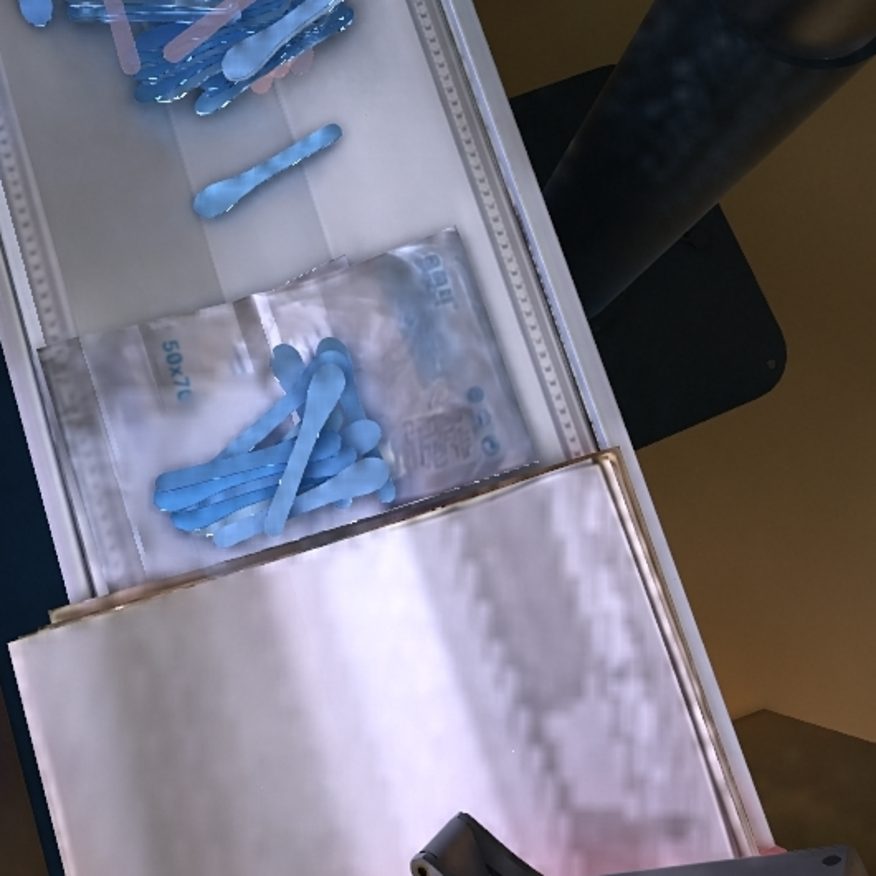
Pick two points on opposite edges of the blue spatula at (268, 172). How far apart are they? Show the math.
Actual size ≈ 11.9 cm
Endpoints: (195, 210), (341, 135)
Apparent size = √((341 − 195)² + (210 − 135)²) = 164 px
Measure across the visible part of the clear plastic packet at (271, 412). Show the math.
Actual size ≈ 28.7 cm
Endpoints: (72, 472), (497, 345)
Apparent size = √((497 − 72)² + (472 − 345)²) = 444 px
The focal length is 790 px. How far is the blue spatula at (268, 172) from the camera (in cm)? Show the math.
Distance from the camera = focal length × actual size ÷ apparent size = 790 × 11.9 ÷ 164 = 57.3 cm
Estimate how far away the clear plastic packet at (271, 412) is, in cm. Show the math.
Distance from the camera = focal length × actual size ÷ apparent size = 790 × 28.7 ÷ 444 = 51.1 cm
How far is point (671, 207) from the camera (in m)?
0.72
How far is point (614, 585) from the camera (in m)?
0.49
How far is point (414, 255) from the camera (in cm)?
54.9
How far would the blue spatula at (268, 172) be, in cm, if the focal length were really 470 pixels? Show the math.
Distance from the camera = focal length × actual size ÷ apparent size = 470 × 11.9 ÷ 164 = 34.1 cm
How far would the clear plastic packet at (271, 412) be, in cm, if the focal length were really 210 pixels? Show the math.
Distance from the camera = focal length × actual size ÷ apparent size = 210 × 28.7 ÷ 444 = 13.6 cm
